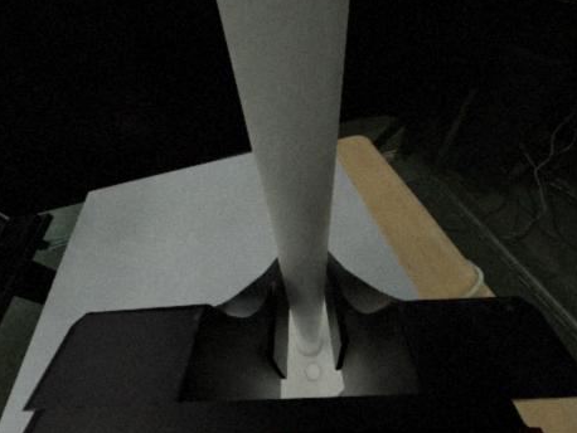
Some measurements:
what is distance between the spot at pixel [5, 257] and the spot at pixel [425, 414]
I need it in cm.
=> 56.5 cm.
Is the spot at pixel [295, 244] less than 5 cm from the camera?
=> Nope.
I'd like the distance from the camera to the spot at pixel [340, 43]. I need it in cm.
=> 3.9 cm.
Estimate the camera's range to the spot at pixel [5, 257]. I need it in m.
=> 0.368 m.
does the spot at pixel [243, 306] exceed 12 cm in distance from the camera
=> Nope.
